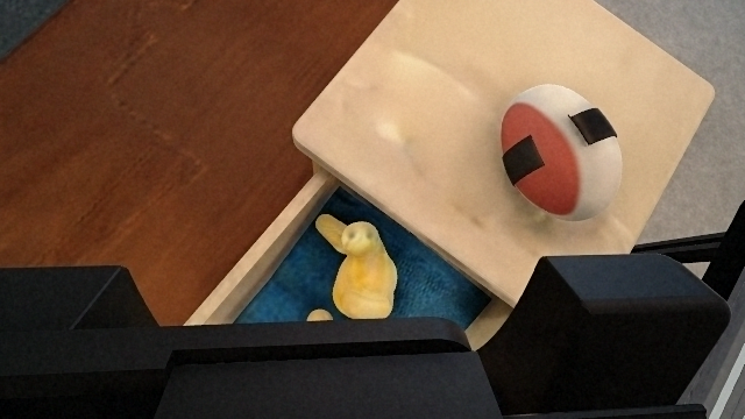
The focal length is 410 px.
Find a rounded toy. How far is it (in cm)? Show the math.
Position in the image: (567, 177)
Opposite edges: (511, 102), (611, 202)
Size in the image = √((611 - 511)² + (202 - 102)²) = 141 px
Actual size ≈ 5.2 cm
Depth = focal length × actual size / size in the image = 410 × 5.2 / 141 = 15.1 cm
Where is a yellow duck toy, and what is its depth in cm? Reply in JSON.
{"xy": [355, 292], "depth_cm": 18.7}
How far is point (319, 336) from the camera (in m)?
0.039
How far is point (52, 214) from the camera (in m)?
0.250
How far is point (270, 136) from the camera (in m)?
0.274
